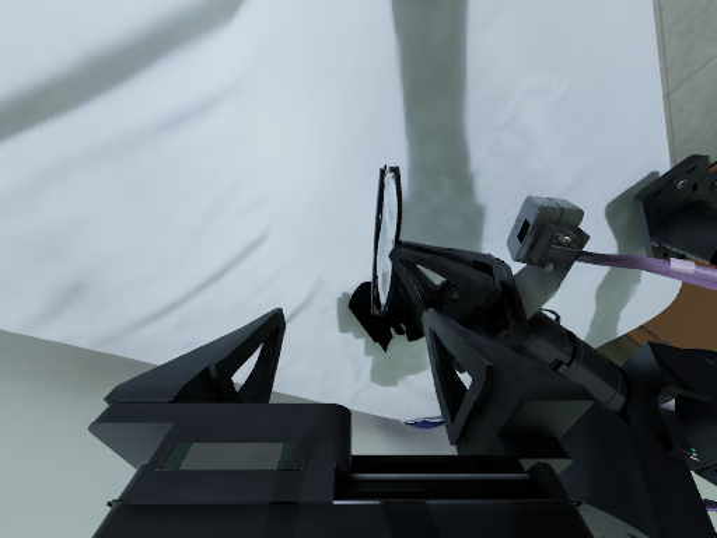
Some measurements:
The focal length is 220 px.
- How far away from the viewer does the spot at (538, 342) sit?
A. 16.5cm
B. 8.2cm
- A. 16.5cm
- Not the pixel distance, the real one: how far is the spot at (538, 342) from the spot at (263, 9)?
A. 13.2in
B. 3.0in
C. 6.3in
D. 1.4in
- A. 13.2in
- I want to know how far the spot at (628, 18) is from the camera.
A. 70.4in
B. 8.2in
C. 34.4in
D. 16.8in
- B. 8.2in
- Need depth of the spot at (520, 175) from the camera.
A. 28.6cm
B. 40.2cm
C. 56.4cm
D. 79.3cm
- A. 28.6cm
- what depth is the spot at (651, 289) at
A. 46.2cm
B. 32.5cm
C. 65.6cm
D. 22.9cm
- A. 46.2cm
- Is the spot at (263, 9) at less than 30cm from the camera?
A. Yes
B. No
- A. Yes
